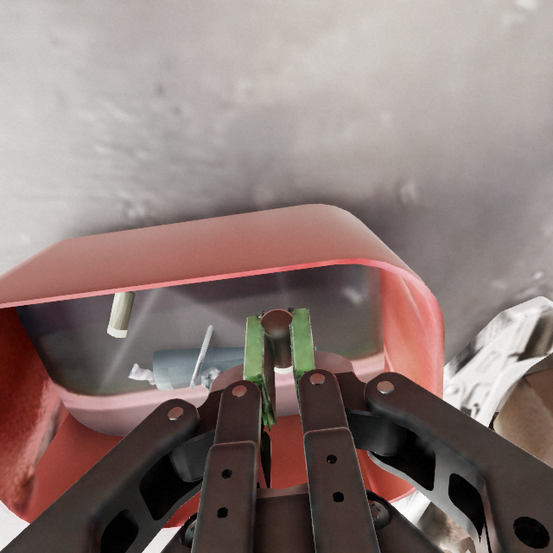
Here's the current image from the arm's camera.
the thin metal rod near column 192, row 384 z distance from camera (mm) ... 193
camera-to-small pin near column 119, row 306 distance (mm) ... 188
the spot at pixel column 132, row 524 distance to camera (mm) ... 109
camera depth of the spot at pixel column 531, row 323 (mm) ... 215
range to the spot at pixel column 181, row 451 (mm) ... 116
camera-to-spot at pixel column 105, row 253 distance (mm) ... 161
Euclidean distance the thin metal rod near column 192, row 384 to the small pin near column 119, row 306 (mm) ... 49
